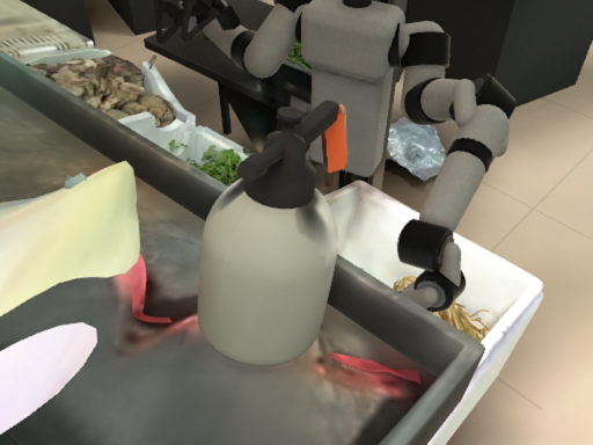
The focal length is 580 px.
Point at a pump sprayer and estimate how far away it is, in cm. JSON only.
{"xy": [249, 262], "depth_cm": 49.4}
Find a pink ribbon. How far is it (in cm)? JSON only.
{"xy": [375, 369], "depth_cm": 57.9}
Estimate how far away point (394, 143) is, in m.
2.654
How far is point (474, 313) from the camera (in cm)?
106.7
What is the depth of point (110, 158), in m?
0.852
